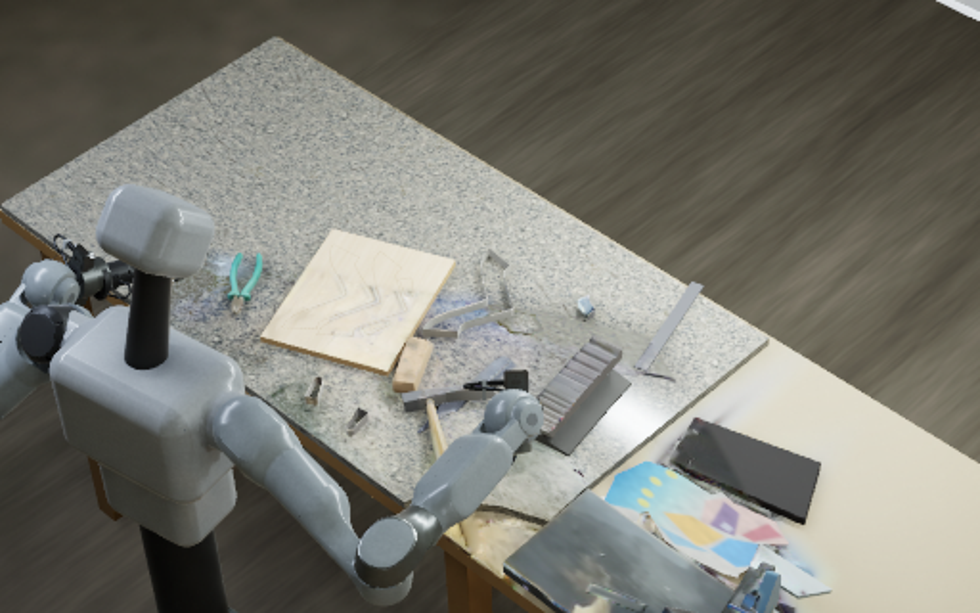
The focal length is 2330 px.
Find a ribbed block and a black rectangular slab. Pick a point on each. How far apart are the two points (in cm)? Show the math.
Ribbed block: at (561, 430), depth ≈ 427.3 cm
Black rectangular slab: at (741, 466), depth ≈ 421.6 cm
Difference in the image plane ≈ 33.0 cm
Depth difference = 427.3 − 421.6 = 5.7 cm
Straight-line distance = √(difference in the image plane² + depth difference²) = √(33.0² + 5.7²) = 33.5 cm
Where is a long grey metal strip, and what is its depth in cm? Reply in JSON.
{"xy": [691, 290], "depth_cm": 454.3}
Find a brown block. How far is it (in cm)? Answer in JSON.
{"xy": [408, 372], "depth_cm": 437.2}
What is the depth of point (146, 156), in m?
4.902
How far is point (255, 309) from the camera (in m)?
4.554
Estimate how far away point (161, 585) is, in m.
4.221
